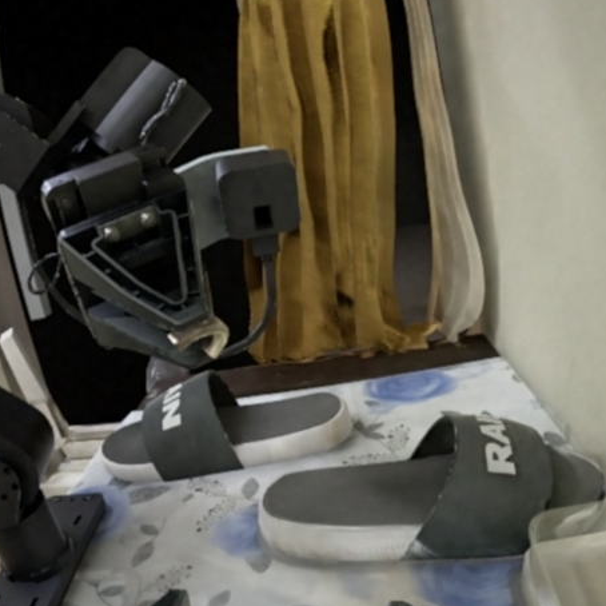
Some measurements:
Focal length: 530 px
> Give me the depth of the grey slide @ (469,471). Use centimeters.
~33.5cm
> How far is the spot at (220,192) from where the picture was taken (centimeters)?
~27.0cm
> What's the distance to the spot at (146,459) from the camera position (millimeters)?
~511mm
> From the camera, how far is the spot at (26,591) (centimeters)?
~33.4cm
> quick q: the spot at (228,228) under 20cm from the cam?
No
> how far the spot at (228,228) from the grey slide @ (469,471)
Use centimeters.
~22.5cm
